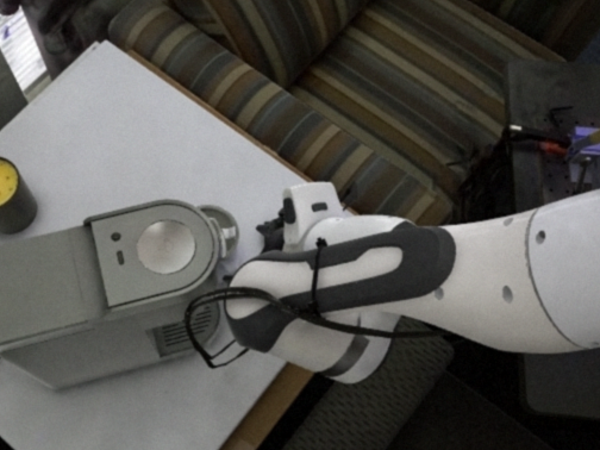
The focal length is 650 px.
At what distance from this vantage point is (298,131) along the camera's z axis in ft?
3.83

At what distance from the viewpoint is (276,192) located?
1.06 m

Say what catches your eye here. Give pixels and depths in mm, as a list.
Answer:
- gray coffee maker (143, 252): 679 mm

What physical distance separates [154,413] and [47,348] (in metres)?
0.25

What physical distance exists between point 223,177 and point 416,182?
1.113 feet

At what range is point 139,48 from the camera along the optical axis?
1.21m

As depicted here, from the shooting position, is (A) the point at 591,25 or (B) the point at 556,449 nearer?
(A) the point at 591,25

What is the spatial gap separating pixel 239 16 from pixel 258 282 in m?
0.78

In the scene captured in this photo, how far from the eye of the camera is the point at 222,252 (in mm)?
698

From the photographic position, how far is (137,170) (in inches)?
41.41

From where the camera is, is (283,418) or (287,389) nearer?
(287,389)

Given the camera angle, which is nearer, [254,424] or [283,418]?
[254,424]

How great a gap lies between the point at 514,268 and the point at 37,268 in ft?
1.57

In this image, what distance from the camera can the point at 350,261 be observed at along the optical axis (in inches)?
21.53

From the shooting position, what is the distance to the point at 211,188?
3.451 feet

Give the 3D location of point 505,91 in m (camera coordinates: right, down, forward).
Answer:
(0.342, -0.224, 1.135)

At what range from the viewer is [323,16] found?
1380mm

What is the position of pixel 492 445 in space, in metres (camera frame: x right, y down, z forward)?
(0.340, 0.393, 1.173)
